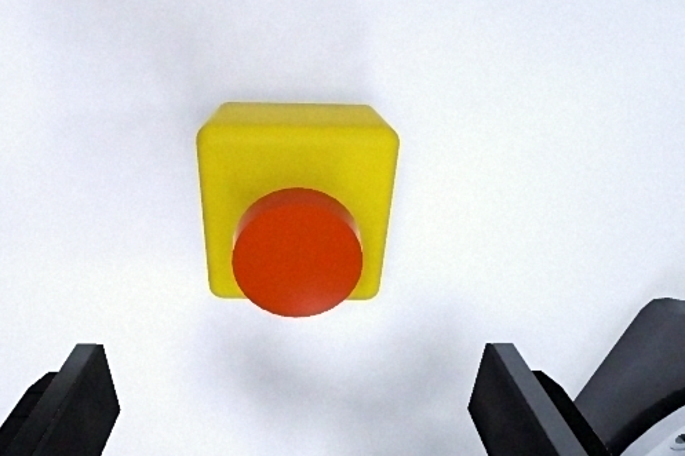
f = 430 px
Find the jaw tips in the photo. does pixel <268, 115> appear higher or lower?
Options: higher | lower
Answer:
higher
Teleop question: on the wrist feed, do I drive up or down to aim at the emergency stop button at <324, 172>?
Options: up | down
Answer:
up
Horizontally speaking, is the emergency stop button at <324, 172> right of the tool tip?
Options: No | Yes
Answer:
Yes
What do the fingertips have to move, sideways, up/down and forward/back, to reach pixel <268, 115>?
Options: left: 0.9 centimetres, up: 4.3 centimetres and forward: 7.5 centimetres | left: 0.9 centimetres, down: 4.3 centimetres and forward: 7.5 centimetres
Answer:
left: 0.9 centimetres, up: 4.3 centimetres and forward: 7.5 centimetres
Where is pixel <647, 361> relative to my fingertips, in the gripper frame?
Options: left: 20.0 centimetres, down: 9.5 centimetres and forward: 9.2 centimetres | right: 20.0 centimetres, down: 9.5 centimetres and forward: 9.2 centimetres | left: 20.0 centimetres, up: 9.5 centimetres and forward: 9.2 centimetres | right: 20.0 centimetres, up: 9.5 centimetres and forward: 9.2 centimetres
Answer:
right: 20.0 centimetres, down: 9.5 centimetres and forward: 9.2 centimetres
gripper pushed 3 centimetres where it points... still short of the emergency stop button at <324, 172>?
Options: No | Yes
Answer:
Yes
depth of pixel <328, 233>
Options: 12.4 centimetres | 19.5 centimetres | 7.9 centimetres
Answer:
12.4 centimetres
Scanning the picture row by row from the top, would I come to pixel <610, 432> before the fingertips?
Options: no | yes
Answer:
no
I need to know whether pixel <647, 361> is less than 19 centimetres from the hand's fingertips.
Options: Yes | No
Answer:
No
